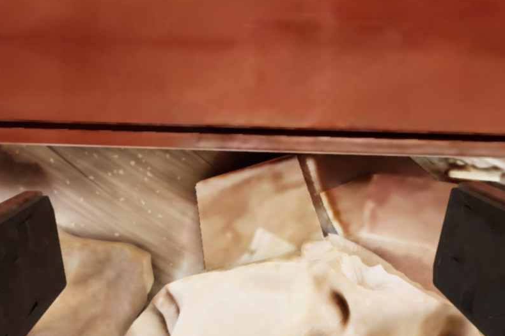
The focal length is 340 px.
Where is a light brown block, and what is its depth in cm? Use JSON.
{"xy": [270, 226], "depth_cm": 18.5}
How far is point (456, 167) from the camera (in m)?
0.880
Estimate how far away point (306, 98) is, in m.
0.157
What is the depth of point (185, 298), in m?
0.164
